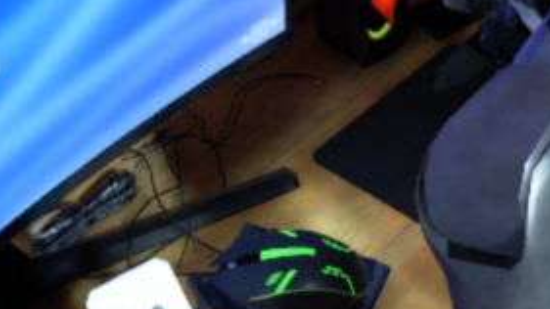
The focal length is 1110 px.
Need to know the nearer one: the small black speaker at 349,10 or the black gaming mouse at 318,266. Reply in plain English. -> the black gaming mouse
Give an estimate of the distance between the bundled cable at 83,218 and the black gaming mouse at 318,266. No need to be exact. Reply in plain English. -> I'd say 9 inches.
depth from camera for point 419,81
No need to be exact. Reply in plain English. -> I'd estimate 43 inches.
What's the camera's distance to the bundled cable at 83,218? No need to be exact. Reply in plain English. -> Estimated at 38 inches.
